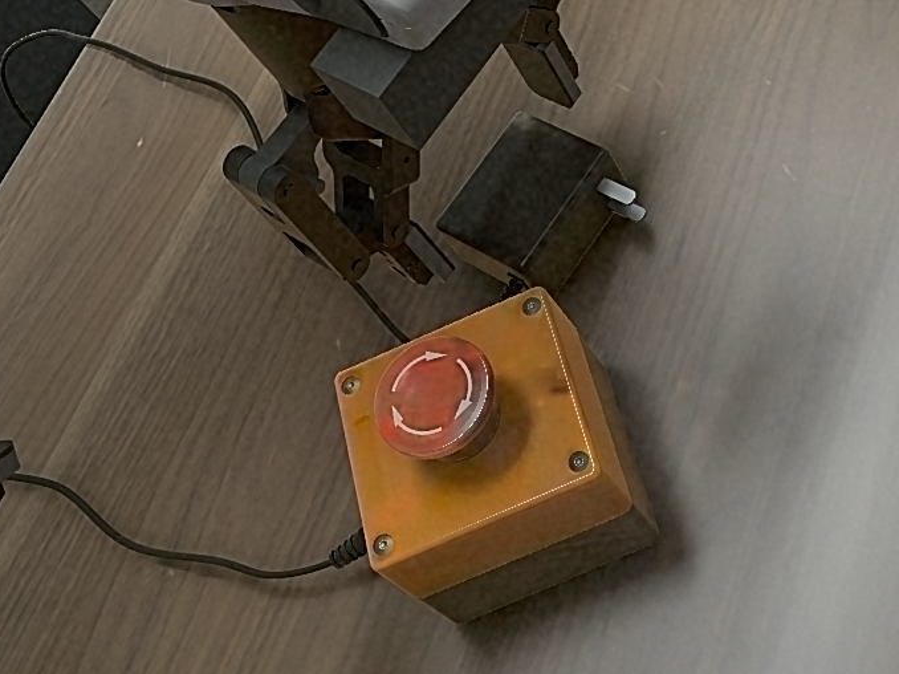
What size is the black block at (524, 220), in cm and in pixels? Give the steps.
Actual size ~ 6.6 cm
Endpoints: (478, 267), (600, 146)
Size in the image = sqrt((600 - 478)**2 + (267 - 146)**2) = 172 px
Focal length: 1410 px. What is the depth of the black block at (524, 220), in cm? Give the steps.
Distance from the camera = focal length * actual size / size in the image = 1410 * 6.6 / 172 = 54.1 cm
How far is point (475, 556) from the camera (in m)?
0.433
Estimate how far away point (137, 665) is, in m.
0.502
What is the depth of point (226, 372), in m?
0.557
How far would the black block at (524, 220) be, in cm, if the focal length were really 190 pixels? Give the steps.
Distance from the camera = focal length * actual size / size in the image = 190 * 6.6 / 172 = 7.3 cm
